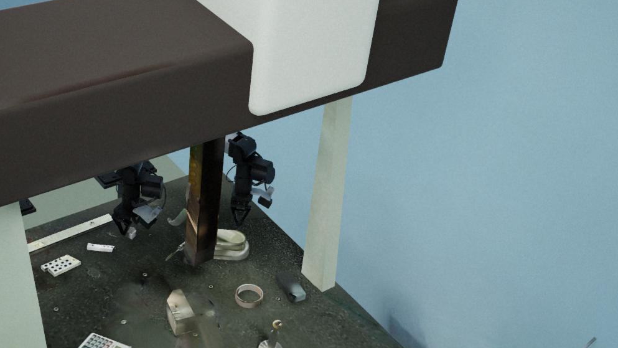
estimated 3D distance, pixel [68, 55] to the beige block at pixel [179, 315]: 3.6 feet
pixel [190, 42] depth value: 5.9 feet
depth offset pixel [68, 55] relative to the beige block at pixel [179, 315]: -2.9 feet
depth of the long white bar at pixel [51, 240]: 9.3 feet
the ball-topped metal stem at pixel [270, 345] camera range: 8.4 feet
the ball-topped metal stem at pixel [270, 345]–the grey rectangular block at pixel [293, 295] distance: 0.8 feet
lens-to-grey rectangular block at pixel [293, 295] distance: 9.0 feet
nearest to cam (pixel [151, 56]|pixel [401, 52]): Pixel [151, 56]
